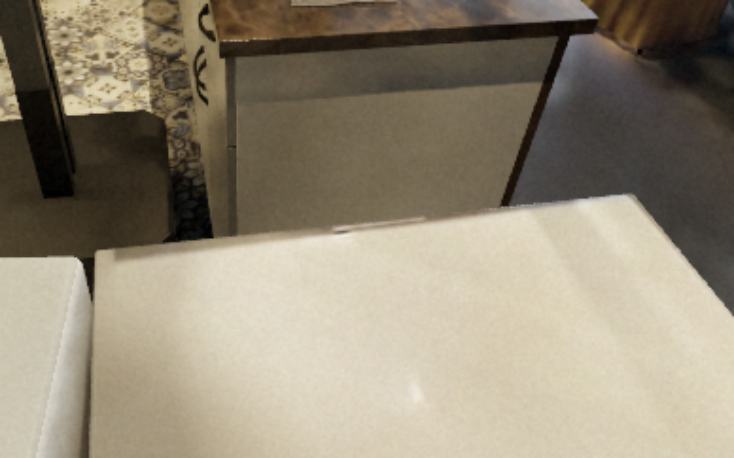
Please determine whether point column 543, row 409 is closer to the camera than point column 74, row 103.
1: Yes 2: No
1
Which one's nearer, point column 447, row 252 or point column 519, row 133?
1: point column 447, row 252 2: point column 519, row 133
1
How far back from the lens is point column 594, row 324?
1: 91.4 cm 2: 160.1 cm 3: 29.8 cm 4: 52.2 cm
1
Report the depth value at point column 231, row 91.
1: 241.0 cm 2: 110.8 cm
2
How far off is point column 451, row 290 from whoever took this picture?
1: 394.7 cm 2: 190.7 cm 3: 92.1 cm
3
